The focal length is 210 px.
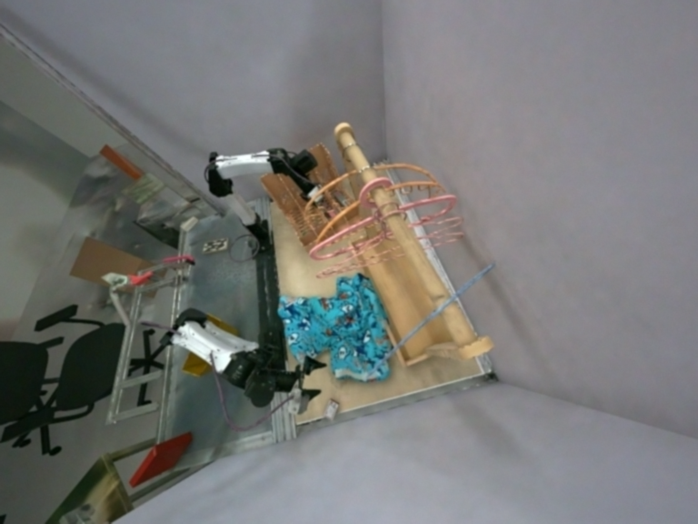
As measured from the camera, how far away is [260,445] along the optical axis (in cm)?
77.3

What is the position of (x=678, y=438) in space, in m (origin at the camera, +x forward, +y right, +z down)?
(0.265, 0.417, 0.224)

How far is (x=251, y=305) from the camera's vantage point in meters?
1.006

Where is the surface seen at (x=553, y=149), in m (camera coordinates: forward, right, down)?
(0.312, 0.306, -0.167)

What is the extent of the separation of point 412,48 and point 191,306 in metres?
1.378

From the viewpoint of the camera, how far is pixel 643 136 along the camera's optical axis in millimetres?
220

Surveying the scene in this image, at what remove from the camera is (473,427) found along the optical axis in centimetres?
45.3

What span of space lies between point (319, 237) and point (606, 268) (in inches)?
21.02

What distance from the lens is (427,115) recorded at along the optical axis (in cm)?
63.7

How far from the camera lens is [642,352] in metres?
0.284

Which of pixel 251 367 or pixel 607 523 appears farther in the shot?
pixel 251 367

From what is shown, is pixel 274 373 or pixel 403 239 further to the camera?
pixel 274 373

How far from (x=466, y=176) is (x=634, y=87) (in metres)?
0.329

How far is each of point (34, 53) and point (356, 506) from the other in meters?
1.422

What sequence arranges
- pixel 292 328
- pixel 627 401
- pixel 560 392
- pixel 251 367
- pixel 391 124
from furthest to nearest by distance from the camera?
pixel 391 124 > pixel 292 328 > pixel 251 367 > pixel 560 392 > pixel 627 401

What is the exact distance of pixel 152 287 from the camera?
1.173 metres

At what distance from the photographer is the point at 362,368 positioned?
76.9 cm
